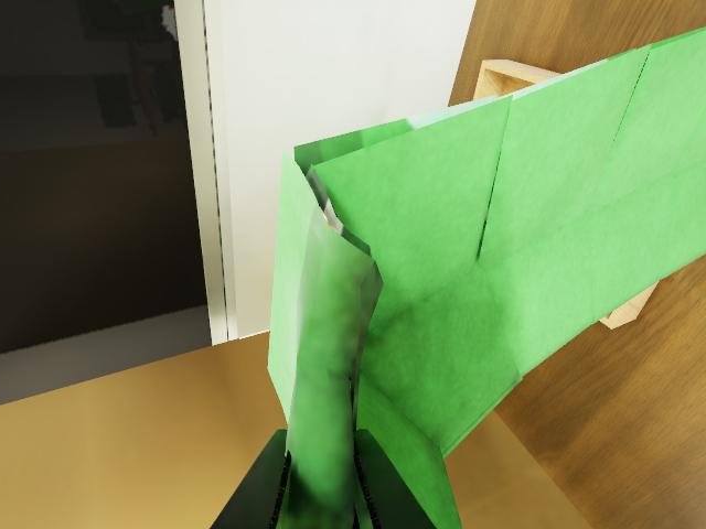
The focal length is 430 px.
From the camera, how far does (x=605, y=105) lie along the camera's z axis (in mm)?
178

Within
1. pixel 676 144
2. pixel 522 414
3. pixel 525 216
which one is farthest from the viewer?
pixel 522 414

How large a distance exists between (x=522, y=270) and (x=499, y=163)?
0.231 ft

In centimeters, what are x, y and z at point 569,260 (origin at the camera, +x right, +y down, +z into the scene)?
(11.3, -0.2, 23.1)

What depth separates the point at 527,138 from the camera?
0.524 feet

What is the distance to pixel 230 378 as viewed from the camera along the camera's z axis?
0.717m

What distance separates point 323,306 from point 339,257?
0.011 metres

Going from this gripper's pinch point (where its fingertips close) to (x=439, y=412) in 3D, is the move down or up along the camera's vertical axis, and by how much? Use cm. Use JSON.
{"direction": "down", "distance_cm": 2.8}

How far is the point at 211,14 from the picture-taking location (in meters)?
0.491

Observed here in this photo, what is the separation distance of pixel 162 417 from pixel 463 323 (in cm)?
60.0

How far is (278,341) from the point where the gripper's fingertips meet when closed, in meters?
0.050

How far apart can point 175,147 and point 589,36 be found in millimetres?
510

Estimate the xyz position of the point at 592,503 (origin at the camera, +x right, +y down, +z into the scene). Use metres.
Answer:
(0.330, 0.329, 0.609)

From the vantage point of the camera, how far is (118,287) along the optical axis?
25.90 inches

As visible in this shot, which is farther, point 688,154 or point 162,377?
point 162,377

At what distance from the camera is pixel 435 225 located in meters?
0.159

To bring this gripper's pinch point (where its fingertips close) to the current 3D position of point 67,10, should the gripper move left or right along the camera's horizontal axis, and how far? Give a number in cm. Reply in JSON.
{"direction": "left", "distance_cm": 28.7}

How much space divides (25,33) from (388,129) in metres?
0.495

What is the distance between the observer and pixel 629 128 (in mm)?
199

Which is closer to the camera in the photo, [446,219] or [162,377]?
[446,219]

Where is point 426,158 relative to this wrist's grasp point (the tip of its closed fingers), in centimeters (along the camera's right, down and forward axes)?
(2.9, -7.4, 4.4)

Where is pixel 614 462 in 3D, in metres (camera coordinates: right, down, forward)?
(0.334, 0.253, 0.565)

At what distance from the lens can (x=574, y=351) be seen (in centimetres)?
58.2

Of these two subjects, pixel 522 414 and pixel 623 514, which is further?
pixel 522 414

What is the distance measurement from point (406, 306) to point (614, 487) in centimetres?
57.3

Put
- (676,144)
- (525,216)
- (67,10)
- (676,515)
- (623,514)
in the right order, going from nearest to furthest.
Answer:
(525,216)
(676,144)
(67,10)
(676,515)
(623,514)

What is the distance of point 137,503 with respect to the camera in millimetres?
552
